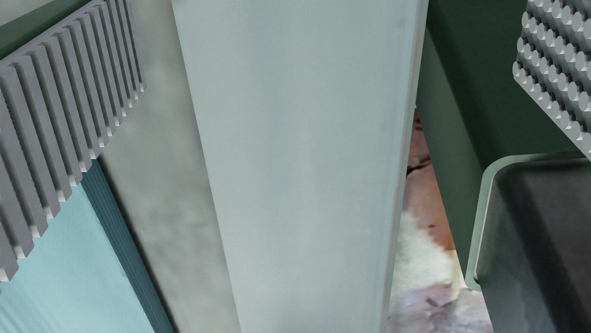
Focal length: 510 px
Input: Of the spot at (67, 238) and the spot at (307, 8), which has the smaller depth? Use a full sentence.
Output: Of the two, the spot at (67, 238) and the spot at (307, 8), the one nearest the camera is the spot at (307, 8).
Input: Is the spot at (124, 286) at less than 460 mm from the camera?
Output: yes
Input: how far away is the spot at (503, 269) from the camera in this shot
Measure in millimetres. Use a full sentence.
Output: The z-distance from the camera to the spot at (503, 269) is 338 mm.
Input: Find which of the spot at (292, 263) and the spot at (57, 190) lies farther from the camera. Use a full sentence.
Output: In terms of distance to the camera, between the spot at (292, 263) and the spot at (57, 190) the larger belongs to the spot at (292, 263).
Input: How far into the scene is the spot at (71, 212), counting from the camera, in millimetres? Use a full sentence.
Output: The picture puts the spot at (71, 212) at a depth of 173 mm.
